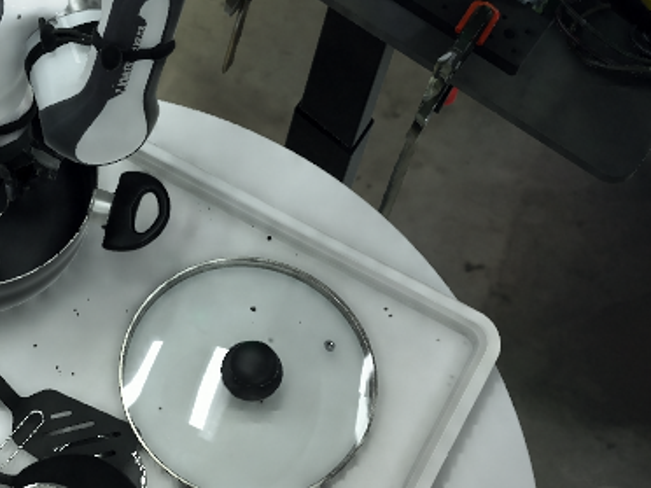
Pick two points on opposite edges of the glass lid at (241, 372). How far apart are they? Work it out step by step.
Physical span ~ 24.6 cm
Opposite edges: (119, 372), (376, 372)
Span in pixels = 376 - 119 = 257 px
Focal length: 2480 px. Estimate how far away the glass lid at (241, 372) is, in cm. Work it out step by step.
Distance = focal length * physical span / span in pixels = 2480 * 24.6 / 257 = 237.4 cm
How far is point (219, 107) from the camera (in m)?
3.276
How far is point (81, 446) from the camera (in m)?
2.318
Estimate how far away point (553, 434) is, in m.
3.125
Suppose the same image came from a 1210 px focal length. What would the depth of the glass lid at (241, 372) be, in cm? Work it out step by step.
Distance = focal length * physical span / span in pixels = 1210 * 24.6 / 257 = 115.8 cm
